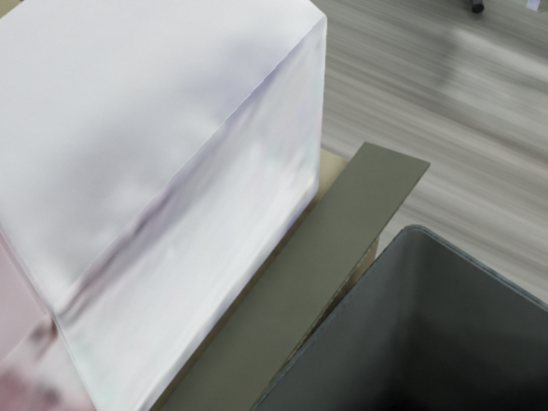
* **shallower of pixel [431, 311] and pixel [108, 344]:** Pixel [108, 344]
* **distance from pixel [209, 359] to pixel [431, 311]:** 10.7 inches
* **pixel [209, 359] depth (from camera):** 26.0 inches
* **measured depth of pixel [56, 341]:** 18.3 inches
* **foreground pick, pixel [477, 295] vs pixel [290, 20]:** Pixel [290, 20]
